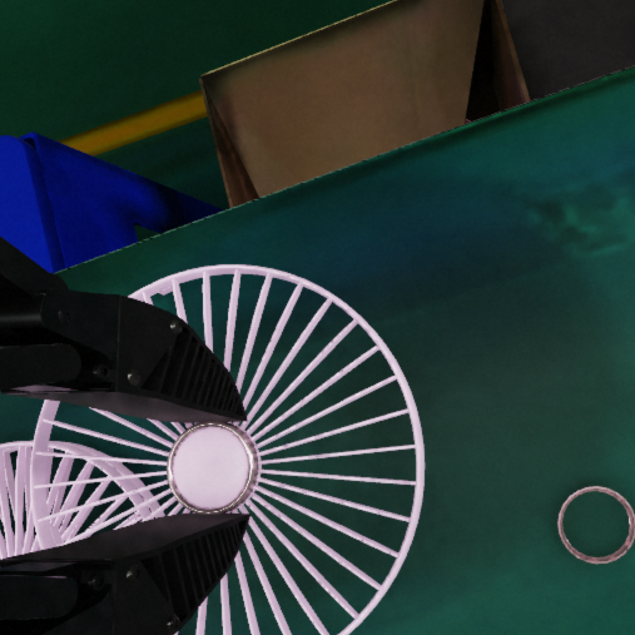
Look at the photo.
Tell me the distance from the viewpoint to the spot at pixel (487, 10). Answer in centimetres. Leave out the unit.
=> 70.0
What's the as-the-crow-flies distance from the spot at pixel (264, 21) to the spot at pixel (191, 41) in centimetres? Leave out the unit.
=> 16.6
Which object lies further away from the lens, the spot at pixel (564, 59) or the spot at pixel (149, 390)?
=> spot at pixel (564, 59)
Who's farther from the camera here, the spot at pixel (412, 438) or the spot at pixel (264, 21)?
=> spot at pixel (264, 21)
Which lies at the greater depth: the spot at pixel (629, 362) or the spot at pixel (191, 41)?
=> spot at pixel (191, 41)
Please determine how far apart the spot at pixel (564, 59) and the spot at pixel (487, 10) are. Answer in centimetres. Leave out the unit.
=> 16.2
What's the length of the vector from the spot at pixel (412, 438) to the spot at pixel (149, 390) in centimetres? Leave out the unit.
=> 12.1
